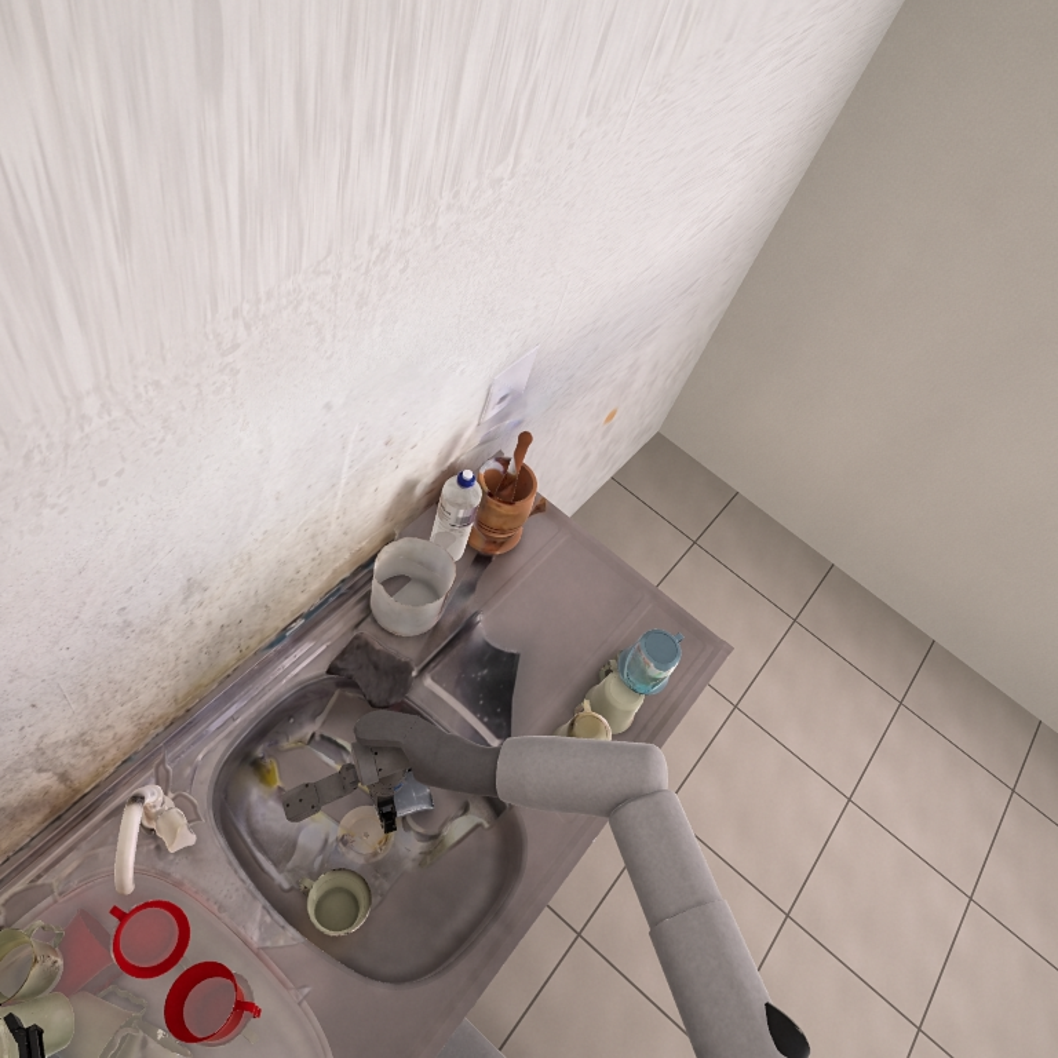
Q: Does the green mug at pixel (x=343, y=908) measure less than 0.04 m from side to side? Write 1 for yes and 0 for no.
A: 0
Q: Is the green mug at pixel (x=343, y=908) nearer to the camera than the red mug at pixel (x=181, y=1029), or the other way round?
A: the red mug
Q: In terms of distance to the camera, which is greater: the tap spout or the clear plastic bottle at pixel (x=458, y=522)?
A: the clear plastic bottle
Q: Depth estimate for the basin at pixel (x=289, y=985), please. No need to be exact.
A: 1.10 m
